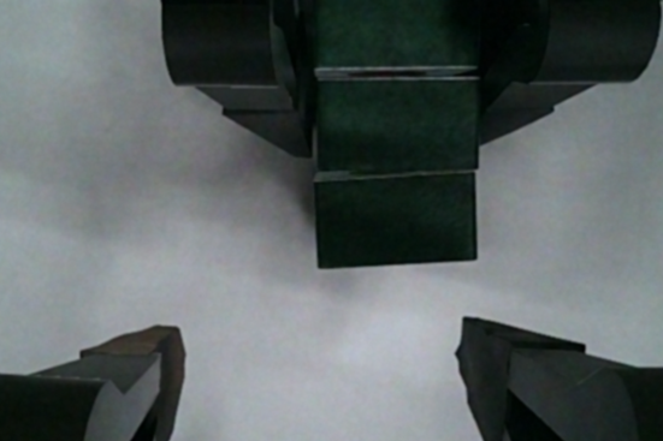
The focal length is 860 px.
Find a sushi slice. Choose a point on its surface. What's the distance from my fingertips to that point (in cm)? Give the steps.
Where the fingertips would meet: at (319, 348), depth ≈ 18.2 cm
Sushi slice: at (394, 208), depth ≈ 19.1 cm
Forward = object depth - fingertip depth = 19.1 - 18.2 = 0.9 cm
Right of the fingertips ≈ 1.7 cm
Down from the fingertips ≈ -3.0 cm
Straight-line distance = √(forward² + right² + down²) = √(0.9² + 1.7² + (-3.0)²) = 3.6 cm
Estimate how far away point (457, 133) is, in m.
0.189
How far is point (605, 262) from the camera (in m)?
0.235
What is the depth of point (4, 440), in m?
0.102
